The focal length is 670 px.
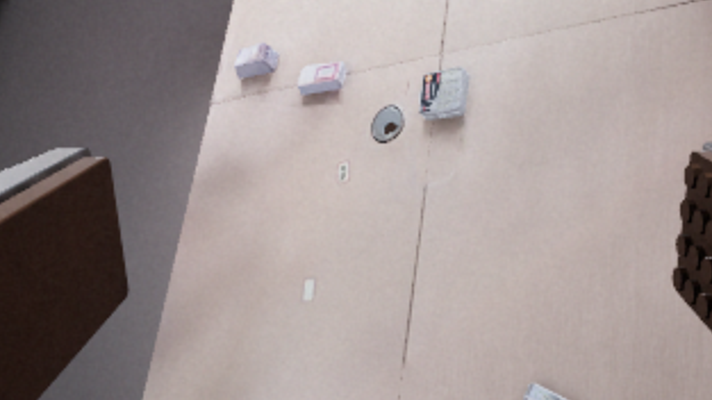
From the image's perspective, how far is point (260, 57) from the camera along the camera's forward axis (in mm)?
1198

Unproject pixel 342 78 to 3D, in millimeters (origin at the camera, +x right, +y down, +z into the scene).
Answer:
(-20, -199, 1093)

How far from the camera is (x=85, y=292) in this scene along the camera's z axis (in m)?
0.084

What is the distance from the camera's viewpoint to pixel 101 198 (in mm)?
88

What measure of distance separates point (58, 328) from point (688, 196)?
0.079 m

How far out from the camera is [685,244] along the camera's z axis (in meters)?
0.085

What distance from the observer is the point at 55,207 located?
0.077 m

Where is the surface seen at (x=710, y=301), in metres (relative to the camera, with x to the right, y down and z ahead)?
(0.043, 0.012, 0.079)

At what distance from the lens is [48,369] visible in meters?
0.075

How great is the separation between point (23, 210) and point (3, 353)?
0.046 feet

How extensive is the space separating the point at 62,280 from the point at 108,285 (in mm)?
12

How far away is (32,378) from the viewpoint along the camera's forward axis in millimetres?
72

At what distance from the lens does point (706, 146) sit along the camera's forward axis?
0.085 m
